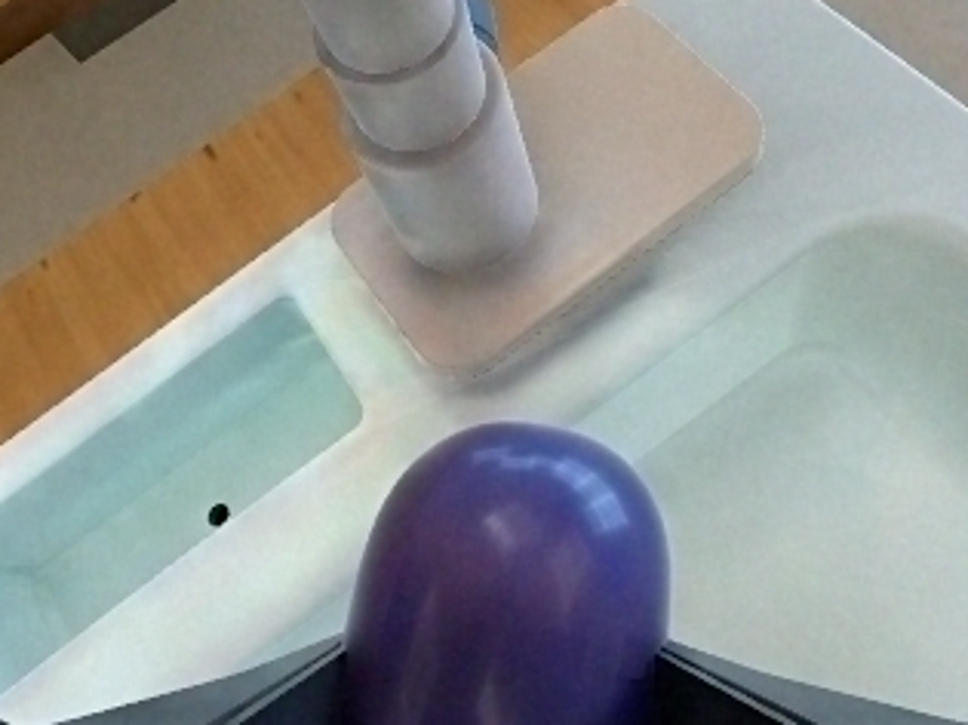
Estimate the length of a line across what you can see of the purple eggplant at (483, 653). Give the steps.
True size ≈ 3.4 cm
Edges: (347, 650), (654, 658)
Apparent size = √((654 − 347)² + (658 − 650)²) = 307 px
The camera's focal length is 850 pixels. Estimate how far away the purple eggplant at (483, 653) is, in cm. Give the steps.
Depth = focal length × true size / apparent size = 850 × 3.4 / 307 = 9.4 cm
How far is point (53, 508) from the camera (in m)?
0.19
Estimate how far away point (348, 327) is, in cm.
17.6
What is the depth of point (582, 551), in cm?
9.2
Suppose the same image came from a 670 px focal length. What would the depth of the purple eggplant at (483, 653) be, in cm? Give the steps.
Depth = focal length × true size / apparent size = 670 × 3.4 / 307 = 7.4 cm
